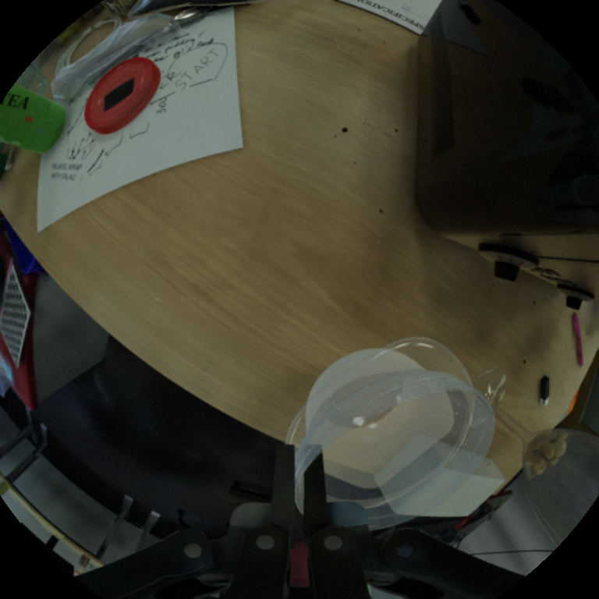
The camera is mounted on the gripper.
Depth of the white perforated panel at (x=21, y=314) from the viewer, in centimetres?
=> approximately 35.0 centimetres
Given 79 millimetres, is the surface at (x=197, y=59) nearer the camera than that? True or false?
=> false
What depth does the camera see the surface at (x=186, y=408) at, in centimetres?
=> approximately 104.6 centimetres
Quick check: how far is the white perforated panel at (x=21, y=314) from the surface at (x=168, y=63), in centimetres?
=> approximately 70.1 centimetres
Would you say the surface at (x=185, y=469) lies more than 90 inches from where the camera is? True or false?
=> false
